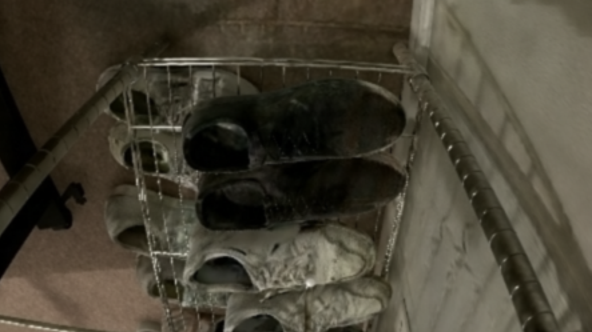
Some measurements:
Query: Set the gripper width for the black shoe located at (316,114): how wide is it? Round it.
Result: Around 9cm.
